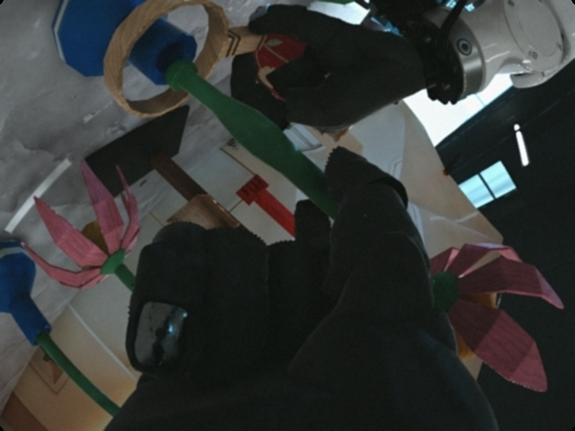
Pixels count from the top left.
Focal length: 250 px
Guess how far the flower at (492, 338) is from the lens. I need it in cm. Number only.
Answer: 7.2
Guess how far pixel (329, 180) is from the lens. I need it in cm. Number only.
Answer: 9.1
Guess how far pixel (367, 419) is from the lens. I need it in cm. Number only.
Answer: 2.1
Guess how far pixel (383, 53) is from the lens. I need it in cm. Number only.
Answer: 12.9
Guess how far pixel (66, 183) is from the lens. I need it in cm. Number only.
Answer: 18.6
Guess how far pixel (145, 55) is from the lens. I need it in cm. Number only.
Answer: 8.8
